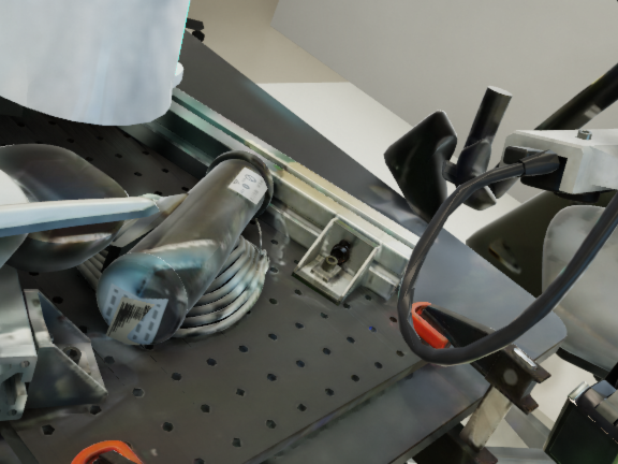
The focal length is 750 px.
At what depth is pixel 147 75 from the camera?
50.4 centimetres

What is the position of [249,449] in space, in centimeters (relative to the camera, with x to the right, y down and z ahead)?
(-3.0, 11.0, 37.8)

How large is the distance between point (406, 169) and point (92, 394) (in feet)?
1.33

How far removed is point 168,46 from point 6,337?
261 mm

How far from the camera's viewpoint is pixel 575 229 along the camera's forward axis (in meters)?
1.40

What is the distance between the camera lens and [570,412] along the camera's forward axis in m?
0.33

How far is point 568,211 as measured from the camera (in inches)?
58.70

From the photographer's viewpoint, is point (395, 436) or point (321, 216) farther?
point (321, 216)

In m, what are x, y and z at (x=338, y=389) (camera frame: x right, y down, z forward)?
(0.017, 0.093, 0.441)

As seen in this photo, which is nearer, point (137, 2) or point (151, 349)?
point (151, 349)

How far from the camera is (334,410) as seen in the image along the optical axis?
0.42 meters

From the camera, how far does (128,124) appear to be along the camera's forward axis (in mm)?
506

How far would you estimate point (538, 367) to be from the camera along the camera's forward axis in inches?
18.79

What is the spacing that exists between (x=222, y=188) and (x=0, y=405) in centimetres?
19.8

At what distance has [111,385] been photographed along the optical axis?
0.38 m

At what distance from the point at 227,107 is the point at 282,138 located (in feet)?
0.21

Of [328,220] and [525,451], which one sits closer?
[328,220]
